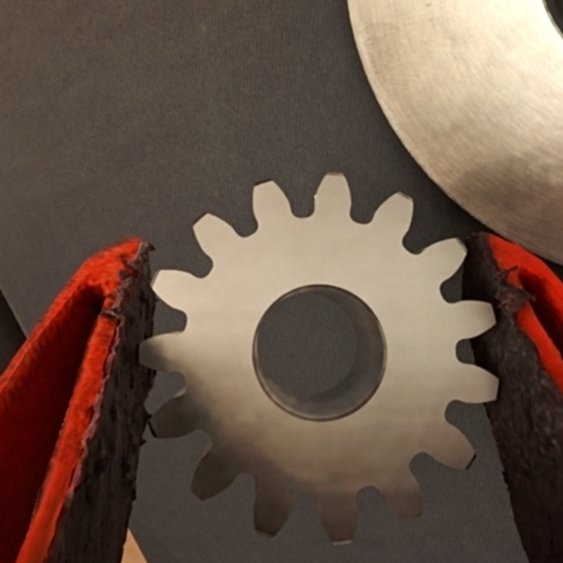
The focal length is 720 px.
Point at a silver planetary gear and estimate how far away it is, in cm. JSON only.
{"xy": [315, 460], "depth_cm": 8.1}
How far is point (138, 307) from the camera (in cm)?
9.0
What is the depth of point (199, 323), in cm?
8.3
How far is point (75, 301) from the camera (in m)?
0.09
